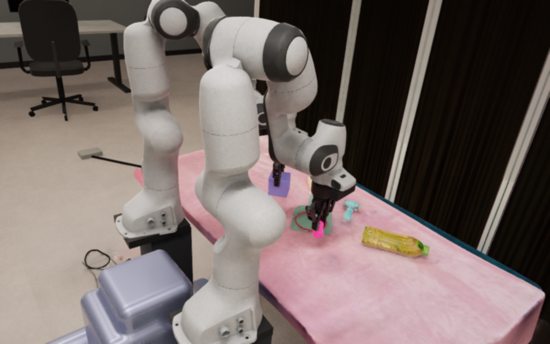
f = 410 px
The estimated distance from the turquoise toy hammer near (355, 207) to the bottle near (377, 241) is 0.23 metres.
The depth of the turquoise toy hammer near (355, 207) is 1.53 metres.
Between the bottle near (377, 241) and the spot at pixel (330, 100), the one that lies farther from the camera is the spot at pixel (330, 100).
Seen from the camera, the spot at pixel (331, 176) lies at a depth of 1.13 metres.
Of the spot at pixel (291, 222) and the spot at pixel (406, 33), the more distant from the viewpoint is the spot at pixel (406, 33).
